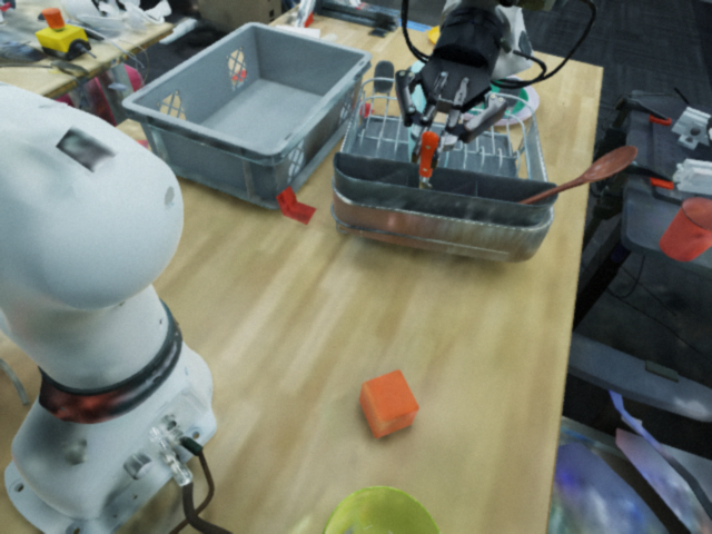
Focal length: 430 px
The distance from the camera to the dish rack at column 483, row 244 is 601mm.
The depth at the orange block at column 378, row 394 is 487mm.
In this image, the depth of the grey plastic bin at column 261, row 144 is roughly 854mm.
The camera is separated from point column 494, row 1 by 459mm.
Point column 503, row 257 is at a depth of 615mm.
Of the brown wooden spoon at column 615, row 161 and the red cup at column 694, row 233, the one sitting further away is the red cup.
The distance between the camera and the cutlery caddy at column 470, row 186 comes out to 606mm.
The depth of point column 675, row 247 is 701mm.
